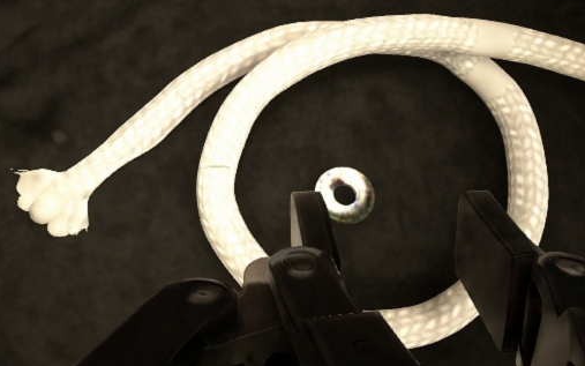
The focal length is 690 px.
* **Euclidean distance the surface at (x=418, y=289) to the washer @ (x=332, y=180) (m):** 0.050
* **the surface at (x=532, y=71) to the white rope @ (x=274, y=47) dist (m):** 0.108
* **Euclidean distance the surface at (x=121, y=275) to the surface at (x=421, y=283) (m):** 0.106
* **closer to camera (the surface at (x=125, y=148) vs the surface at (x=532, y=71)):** surface at (x=125, y=148)
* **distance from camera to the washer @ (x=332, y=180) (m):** 0.255
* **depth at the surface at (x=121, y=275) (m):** 0.231
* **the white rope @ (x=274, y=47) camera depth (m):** 0.260
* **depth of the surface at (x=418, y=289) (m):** 0.250
